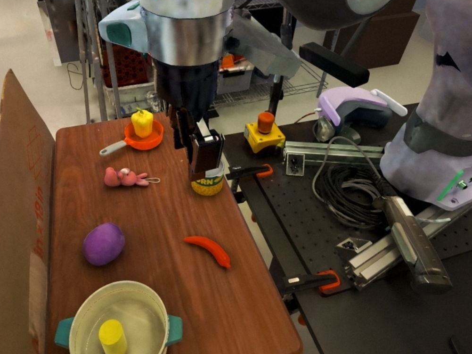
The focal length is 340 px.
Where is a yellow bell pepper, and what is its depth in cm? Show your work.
Pixel: (142, 124)
Opposite edges: (140, 136), (143, 109)
Span in pixels = sqrt((143 - 140)^2 + (136 - 109)^2) = 27 px
Actual span ≈ 6.3 cm
Depth = focal length * actual span / span in pixels = 340 * 6.3 / 27 = 79.3 cm
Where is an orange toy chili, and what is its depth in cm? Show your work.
Pixel: (220, 259)
Opposite edges: (192, 236), (229, 261)
Span in pixels = sqrt((229 - 192)^2 + (261 - 236)^2) = 45 px
Actual span ≈ 7.6 cm
Depth = focal length * actual span / span in pixels = 340 * 7.6 / 45 = 57.4 cm
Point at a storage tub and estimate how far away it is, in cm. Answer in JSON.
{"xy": [231, 86], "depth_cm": 204.3}
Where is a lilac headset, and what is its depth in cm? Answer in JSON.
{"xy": [366, 107], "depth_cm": 88.8}
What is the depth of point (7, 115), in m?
0.644
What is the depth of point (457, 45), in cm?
53.4
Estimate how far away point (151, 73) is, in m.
2.049
